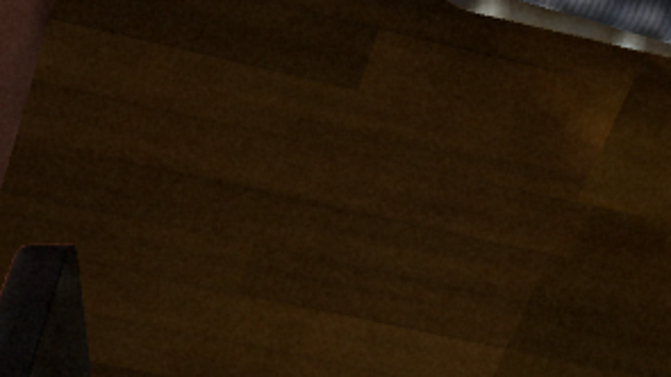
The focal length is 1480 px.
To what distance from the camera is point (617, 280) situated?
1236mm

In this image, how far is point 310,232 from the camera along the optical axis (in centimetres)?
121.0

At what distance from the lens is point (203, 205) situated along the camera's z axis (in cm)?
119.4

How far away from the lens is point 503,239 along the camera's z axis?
121.1cm

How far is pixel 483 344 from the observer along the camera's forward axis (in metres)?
1.28

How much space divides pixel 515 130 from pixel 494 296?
0.571 ft

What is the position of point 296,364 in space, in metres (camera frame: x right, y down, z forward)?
(-0.034, 0.155, 1.304)

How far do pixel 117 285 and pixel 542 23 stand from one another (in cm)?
75.8

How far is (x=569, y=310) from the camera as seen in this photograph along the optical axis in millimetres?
1258

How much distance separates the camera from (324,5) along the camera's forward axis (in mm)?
1076

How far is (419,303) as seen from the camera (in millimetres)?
1256

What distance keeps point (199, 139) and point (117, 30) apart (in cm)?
11.3

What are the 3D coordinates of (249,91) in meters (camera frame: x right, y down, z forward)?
(-0.066, -0.073, 1.125)

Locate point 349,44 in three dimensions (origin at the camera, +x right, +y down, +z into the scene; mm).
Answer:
(10, -107, 1096)

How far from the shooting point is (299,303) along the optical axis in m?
1.26
